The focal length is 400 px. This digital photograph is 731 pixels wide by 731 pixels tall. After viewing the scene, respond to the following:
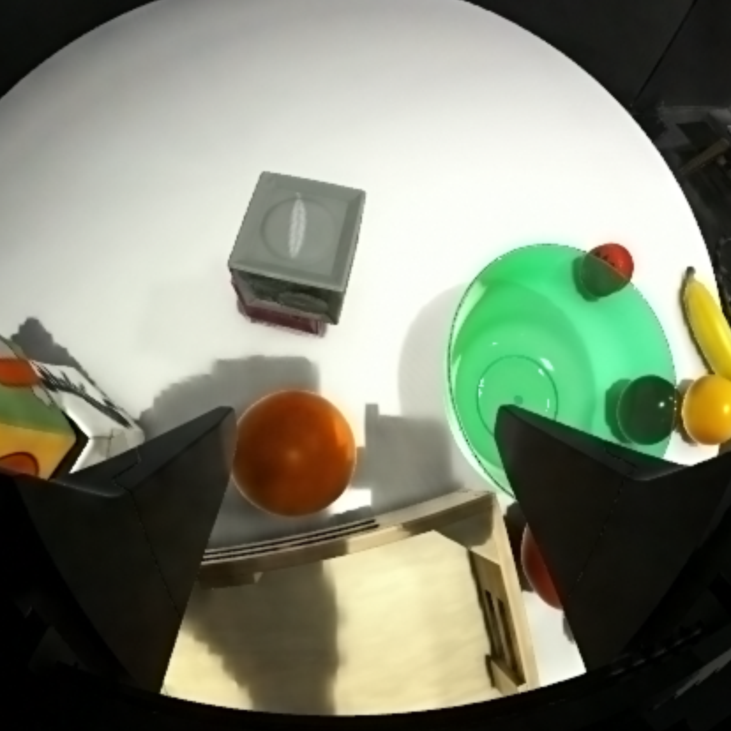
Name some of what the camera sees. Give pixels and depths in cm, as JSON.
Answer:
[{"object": "gray block", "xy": [304, 274], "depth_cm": 17.3}, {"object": "banana", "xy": [721, 345], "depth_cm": 27.0}, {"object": "yellow fruit", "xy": [703, 408], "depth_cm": 24.6}, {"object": "orange fruit", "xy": [286, 477], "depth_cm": 18.5}]

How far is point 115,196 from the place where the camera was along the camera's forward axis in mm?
293

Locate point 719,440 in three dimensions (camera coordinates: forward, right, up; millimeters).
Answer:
(241, 291, -73)

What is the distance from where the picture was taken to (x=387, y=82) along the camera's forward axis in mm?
352

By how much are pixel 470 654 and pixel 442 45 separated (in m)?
0.613

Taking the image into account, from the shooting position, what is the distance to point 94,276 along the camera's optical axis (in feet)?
0.893

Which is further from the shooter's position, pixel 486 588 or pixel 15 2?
pixel 15 2

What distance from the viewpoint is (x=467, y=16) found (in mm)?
414

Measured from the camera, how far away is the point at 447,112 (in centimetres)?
34.6

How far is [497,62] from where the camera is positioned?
1.255 feet

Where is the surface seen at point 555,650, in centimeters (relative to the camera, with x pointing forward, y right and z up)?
(22.9, 14.2, -21.7)

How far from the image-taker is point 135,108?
32.3 cm

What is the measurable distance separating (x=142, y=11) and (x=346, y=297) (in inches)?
24.15

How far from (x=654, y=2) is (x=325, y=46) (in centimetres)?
151.9

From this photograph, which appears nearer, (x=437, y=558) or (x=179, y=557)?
(x=179, y=557)

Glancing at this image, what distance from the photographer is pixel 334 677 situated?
21.2cm

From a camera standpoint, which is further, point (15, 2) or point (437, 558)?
point (15, 2)

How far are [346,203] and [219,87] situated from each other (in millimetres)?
301
